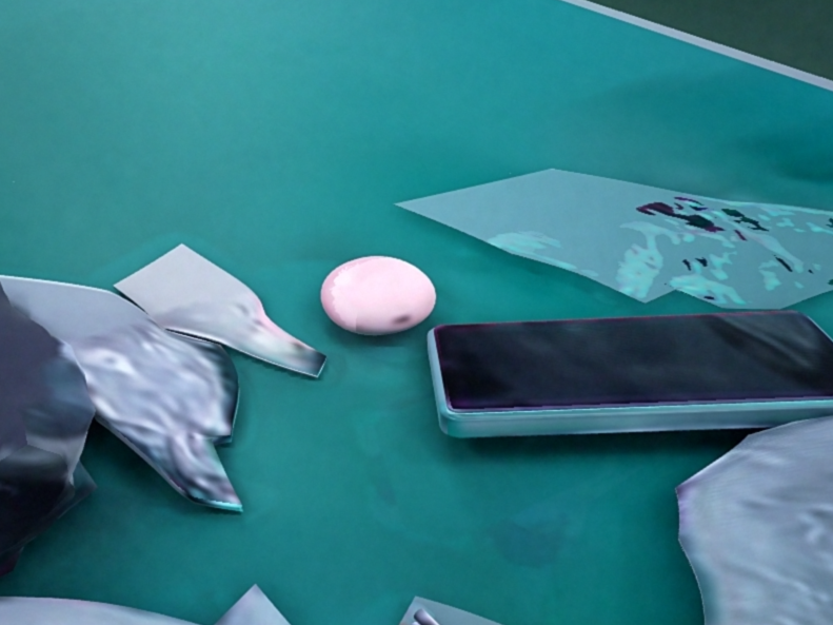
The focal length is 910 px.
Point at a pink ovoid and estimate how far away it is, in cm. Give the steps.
Position in the image: (380, 305)
Edges: (321, 295), (435, 295)
Apparent span = 435 - 321 = 114 px
Physical span: about 5.2 cm
Distance from the camera = focal length * physical span / apparent span = 910 * 5.2 / 114 = 41.5 cm
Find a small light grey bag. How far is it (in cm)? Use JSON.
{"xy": [215, 308], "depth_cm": 43.0}
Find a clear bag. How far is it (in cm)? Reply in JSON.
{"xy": [695, 242], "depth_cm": 44.4}
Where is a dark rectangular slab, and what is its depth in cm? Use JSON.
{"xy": [694, 366], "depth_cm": 35.8}
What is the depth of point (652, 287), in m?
0.426
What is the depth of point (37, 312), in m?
0.412
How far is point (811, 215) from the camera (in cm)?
46.1
